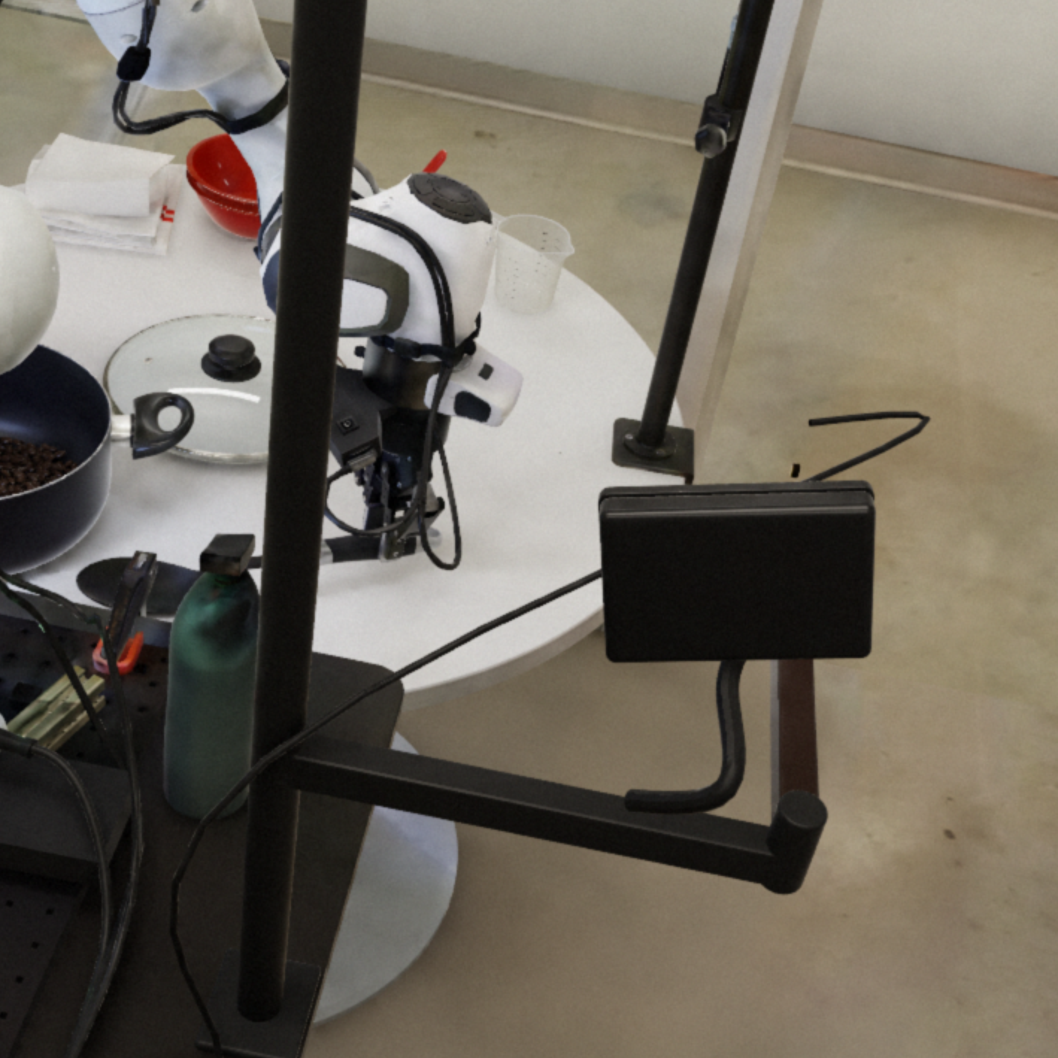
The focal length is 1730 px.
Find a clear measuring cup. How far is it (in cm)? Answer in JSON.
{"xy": [521, 275], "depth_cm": 190.6}
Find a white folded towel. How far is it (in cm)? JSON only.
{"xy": [81, 176], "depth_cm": 194.2}
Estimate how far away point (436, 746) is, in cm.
241.5
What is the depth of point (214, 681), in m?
1.07
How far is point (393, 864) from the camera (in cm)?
222.1
